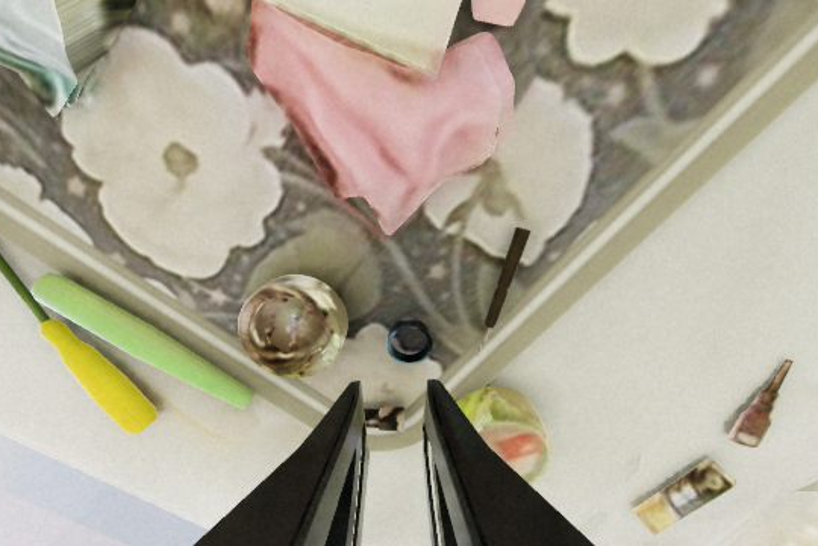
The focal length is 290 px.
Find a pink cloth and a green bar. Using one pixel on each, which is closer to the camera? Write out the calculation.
Pink cloth: at (334, 111), depth ≈ 11.0 cm
Green bar: at (91, 305), depth ≈ 13.4 cm
Compare the depths: 11.0 < 13.4
Closer to the camera: pink cloth
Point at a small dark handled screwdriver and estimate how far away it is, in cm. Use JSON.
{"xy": [518, 238], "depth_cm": 12.6}
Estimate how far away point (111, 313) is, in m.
0.137
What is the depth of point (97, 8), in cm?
10.0
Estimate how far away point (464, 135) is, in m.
0.117
